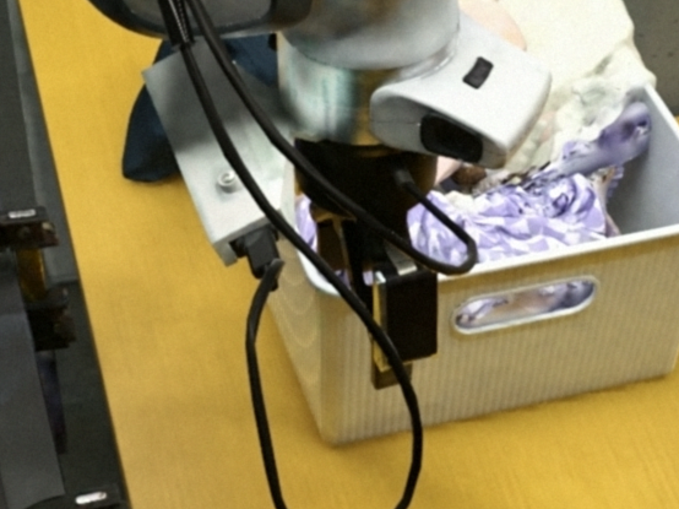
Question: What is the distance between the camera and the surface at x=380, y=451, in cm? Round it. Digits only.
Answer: 121

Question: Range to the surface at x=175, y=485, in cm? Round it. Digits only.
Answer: 119

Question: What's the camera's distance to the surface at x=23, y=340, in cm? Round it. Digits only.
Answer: 117

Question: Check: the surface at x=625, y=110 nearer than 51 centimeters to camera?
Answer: no

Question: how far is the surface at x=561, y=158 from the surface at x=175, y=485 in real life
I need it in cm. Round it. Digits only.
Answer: 36

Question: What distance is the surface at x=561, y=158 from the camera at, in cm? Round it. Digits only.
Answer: 125

